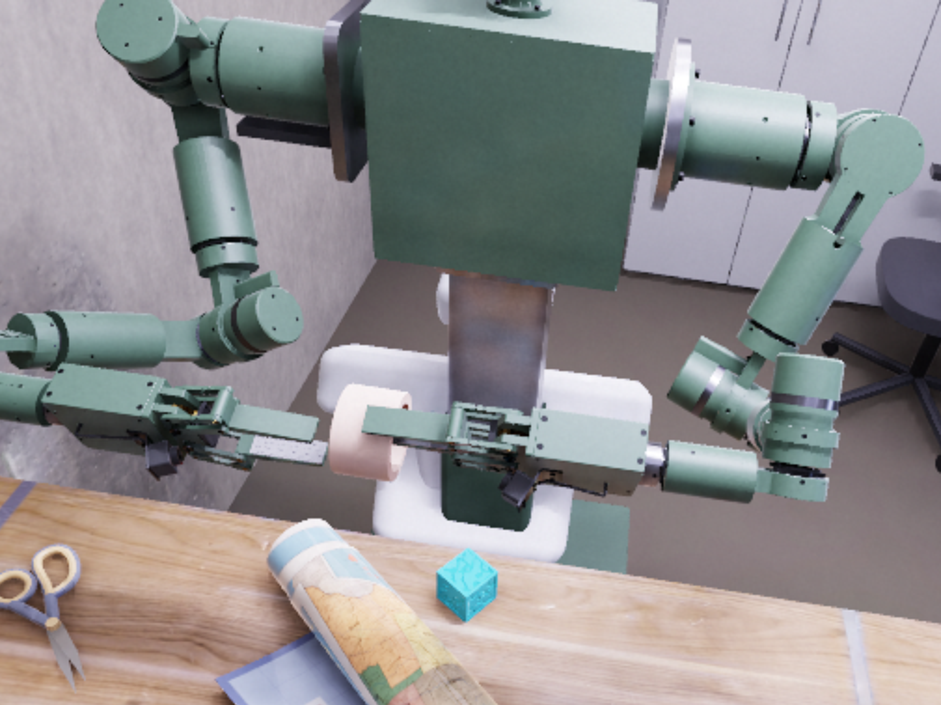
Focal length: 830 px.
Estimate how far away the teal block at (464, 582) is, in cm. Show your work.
True size ≈ 7.5 cm
Endpoints: (445, 563), (488, 606)
Apparent size = √((488 − 445)² + (606 − 563)²) = 61 px
Depth = focal length × true size ÷ apparent size = 830 × 7.5 ÷ 61 = 102.0 cm
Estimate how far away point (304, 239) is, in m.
2.38
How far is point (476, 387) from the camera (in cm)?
114.2
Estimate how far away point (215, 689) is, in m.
0.86
